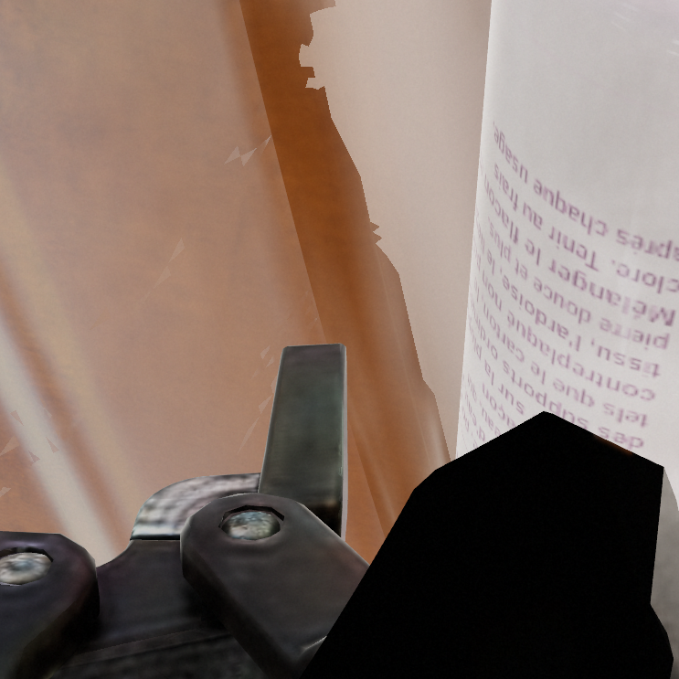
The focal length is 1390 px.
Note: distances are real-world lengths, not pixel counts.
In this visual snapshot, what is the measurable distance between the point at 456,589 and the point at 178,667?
0.097 m

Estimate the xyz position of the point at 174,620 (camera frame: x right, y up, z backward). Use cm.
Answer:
(-1.3, -2.3, -11.4)

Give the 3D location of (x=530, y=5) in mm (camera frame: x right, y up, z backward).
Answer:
(18, 31, -127)

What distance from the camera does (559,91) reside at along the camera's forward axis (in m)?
0.129

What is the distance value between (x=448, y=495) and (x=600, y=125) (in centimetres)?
11.3

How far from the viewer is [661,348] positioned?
0.144 meters

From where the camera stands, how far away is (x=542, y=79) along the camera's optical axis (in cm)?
13.0

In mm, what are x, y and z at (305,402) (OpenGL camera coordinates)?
(-3, -6, -144)

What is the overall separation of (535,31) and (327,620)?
0.058m

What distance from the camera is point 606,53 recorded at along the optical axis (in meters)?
0.121

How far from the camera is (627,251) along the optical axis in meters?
0.136

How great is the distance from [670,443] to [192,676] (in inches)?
2.56

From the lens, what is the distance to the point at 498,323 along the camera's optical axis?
0.161 meters

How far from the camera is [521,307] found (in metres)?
0.154

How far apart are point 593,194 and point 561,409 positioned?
34 millimetres

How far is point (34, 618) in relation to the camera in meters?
0.106

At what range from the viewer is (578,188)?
13.4 cm
